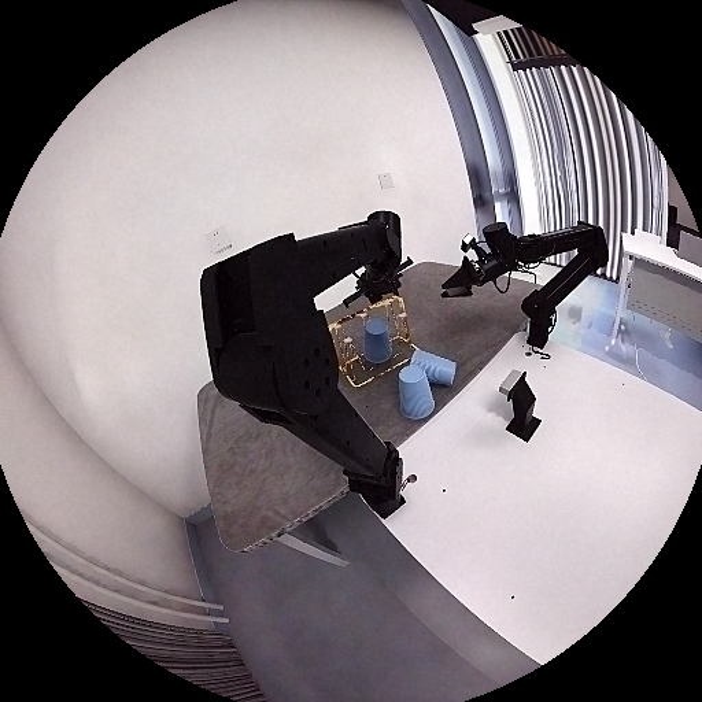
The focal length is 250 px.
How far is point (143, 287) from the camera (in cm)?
70.8
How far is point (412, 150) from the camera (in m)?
1.113
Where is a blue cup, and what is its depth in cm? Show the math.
Position in the image: (412, 401)
Endpoints: (400, 393), (430, 391)
Span in the image = sqrt((430 - 400)**2 + (393 - 391)**2) = 30 px
Real span ~ 6.6 cm
Distance = focal length * real span / span in the image = 250 * 6.6 / 30 = 55.0 cm
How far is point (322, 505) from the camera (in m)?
0.447
